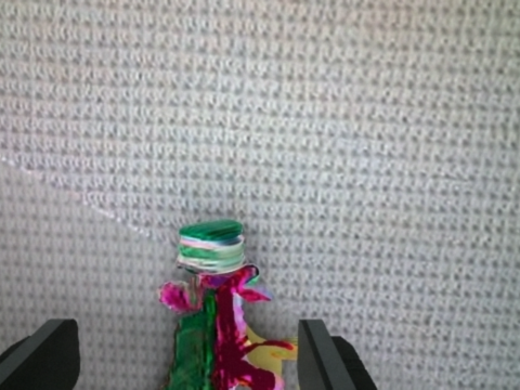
wrist-cam TCP alignment to the spot at (314, 160) = 2.6 inches right / 2.1 inches up
the spot at (430, 271) offset from gripper (L/R) = 5.9 inches right
L/R of the spot at (368, 260) w.r.t. gripper = right
